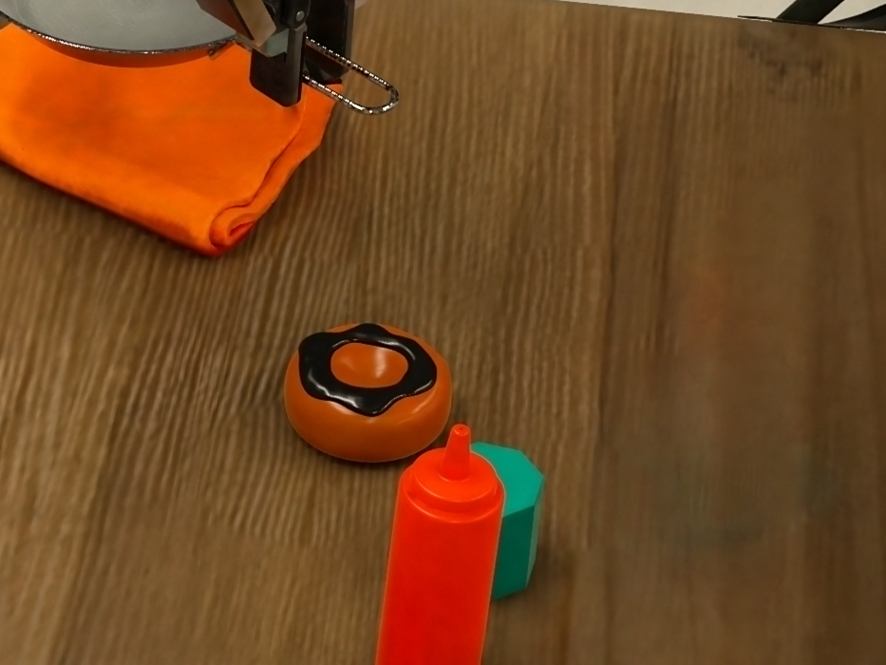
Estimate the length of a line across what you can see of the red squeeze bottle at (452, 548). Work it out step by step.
Actual size ≈ 3.5 cm
Edge pixels: (391, 540), (495, 555)
Size in the image = sqrt((495 - 391)^2 + (555 - 540)^2) = 105 px
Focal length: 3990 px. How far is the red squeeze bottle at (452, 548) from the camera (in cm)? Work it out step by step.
Depth = focal length * actual size / size in the image = 3990 * 3.5 / 105 = 133.0 cm
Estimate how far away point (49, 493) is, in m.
1.439
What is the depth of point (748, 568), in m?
1.422
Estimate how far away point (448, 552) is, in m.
1.312
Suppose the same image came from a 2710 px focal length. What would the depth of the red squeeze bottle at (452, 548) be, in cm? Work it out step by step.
Depth = focal length * actual size / size in the image = 2710 * 3.5 / 105 = 90.3 cm
